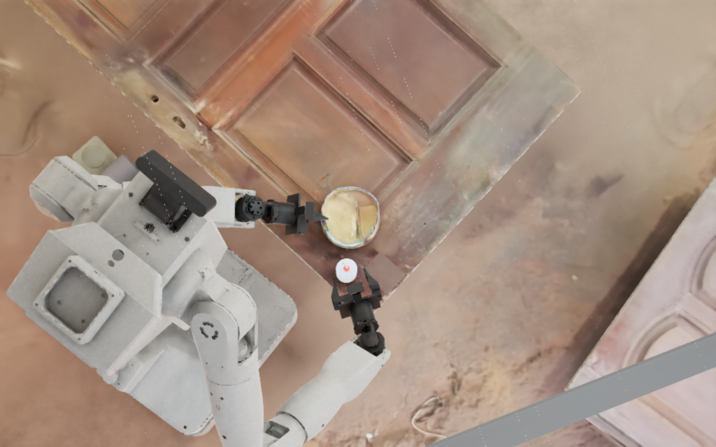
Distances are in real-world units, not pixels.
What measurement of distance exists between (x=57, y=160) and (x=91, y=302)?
367 mm

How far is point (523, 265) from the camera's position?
14.903 ft

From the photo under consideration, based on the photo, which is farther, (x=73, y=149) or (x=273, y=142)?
(x=73, y=149)

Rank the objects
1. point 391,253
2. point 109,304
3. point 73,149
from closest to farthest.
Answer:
point 109,304 < point 391,253 < point 73,149

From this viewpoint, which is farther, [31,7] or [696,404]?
[696,404]

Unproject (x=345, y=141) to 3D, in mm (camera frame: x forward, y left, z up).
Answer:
(3829, 32, 215)

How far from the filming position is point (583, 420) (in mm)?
4485

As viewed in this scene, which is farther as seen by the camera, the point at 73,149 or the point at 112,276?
the point at 73,149

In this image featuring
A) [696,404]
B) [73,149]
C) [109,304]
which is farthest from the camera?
[73,149]

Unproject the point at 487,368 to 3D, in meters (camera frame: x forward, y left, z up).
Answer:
(4.496, -0.397, -0.446)

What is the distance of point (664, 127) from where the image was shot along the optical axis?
462.8 cm

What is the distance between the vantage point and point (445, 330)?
4.505m

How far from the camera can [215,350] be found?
9.981 ft

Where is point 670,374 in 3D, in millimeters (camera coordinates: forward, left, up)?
(1890, -404, -195)

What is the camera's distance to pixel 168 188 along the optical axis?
9.444 feet

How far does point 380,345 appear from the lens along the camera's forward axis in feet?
11.593

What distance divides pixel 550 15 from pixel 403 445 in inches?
56.74

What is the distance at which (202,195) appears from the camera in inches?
113.40

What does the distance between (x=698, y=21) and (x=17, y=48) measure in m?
2.163

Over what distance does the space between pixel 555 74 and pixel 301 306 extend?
1.148 metres

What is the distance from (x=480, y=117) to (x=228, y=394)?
114.7 centimetres

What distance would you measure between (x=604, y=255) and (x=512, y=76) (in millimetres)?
934

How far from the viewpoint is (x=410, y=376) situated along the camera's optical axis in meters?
4.483
